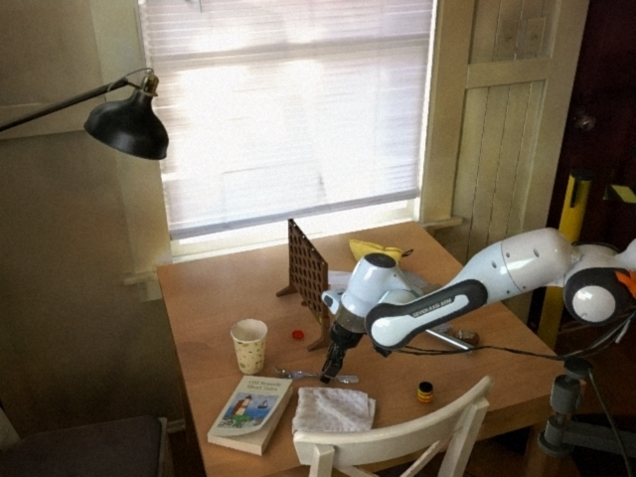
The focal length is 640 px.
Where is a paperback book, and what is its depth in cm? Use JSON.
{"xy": [252, 402], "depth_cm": 141.7}
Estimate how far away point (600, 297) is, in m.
1.083
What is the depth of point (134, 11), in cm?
165.4
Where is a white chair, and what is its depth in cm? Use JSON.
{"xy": [344, 449], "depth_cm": 117.0}
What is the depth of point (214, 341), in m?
1.660
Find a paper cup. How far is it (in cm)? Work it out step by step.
Location: (246, 330)
Edge pixels: (243, 372), (250, 319)
Span in pixels = √((250 − 243)² + (372 − 319)²) = 53 px
Physical span ≈ 13.0 cm
Distance = focal length × physical span / span in pixels = 640 × 13.0 / 53 = 157.0 cm
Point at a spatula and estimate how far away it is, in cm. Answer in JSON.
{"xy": [437, 336], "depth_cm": 163.7}
